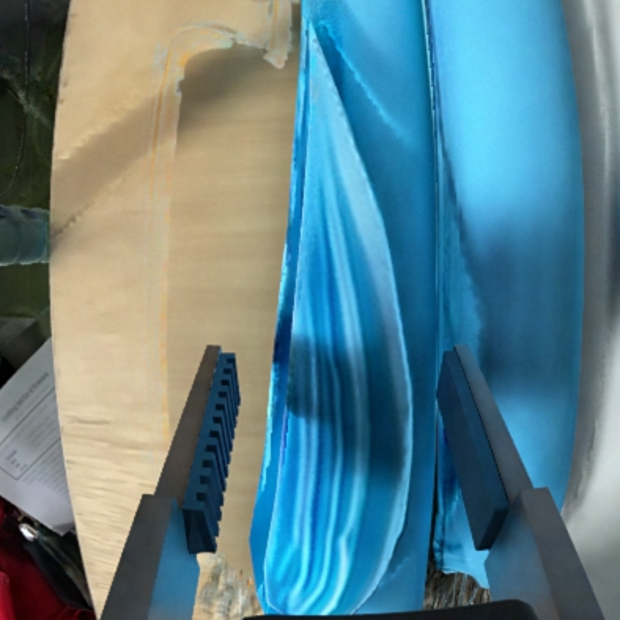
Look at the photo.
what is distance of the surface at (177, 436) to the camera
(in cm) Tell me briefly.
Depth: 9.8 cm.
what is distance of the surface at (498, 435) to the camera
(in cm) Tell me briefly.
Depth: 9.7 cm.
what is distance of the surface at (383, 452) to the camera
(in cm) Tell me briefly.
Depth: 11.7 cm.
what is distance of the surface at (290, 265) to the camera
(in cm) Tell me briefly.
Depth: 14.2 cm.
